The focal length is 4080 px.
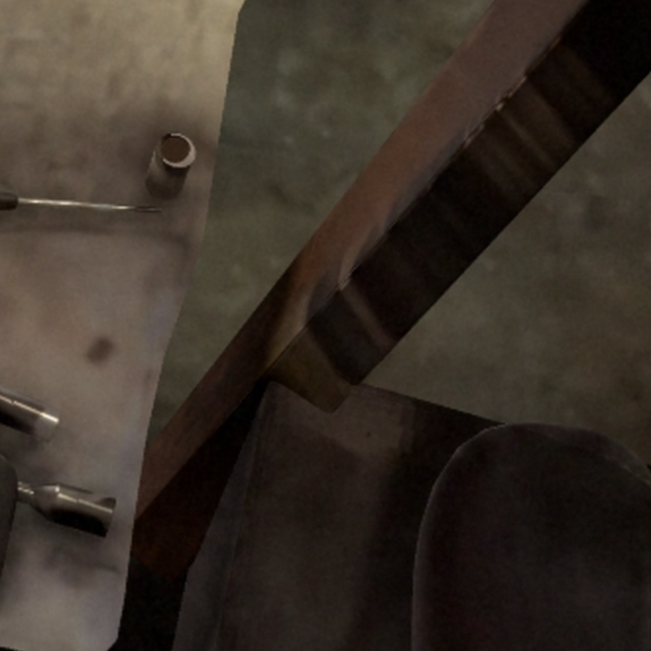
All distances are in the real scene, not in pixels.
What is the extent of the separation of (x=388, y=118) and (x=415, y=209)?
20.73 inches

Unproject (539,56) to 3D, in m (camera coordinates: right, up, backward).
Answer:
(0.086, 0.108, -1.636)

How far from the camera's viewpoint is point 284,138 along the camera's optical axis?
7.436ft

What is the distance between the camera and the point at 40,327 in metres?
1.84

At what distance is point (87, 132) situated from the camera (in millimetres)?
1883

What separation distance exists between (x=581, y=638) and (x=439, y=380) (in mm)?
431

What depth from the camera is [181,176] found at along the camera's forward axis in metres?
1.85

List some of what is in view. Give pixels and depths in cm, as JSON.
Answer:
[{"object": "small socket", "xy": [158, 183], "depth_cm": 186.2}]

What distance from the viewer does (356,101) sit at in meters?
2.29

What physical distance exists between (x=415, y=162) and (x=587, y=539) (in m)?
0.19

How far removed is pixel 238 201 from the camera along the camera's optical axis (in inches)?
88.36

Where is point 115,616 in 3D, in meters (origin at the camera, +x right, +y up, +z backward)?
(-0.092, -0.127, -1.785)

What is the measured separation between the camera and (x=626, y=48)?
160.1 centimetres

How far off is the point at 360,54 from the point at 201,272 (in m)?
0.17

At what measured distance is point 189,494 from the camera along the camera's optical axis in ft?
6.76
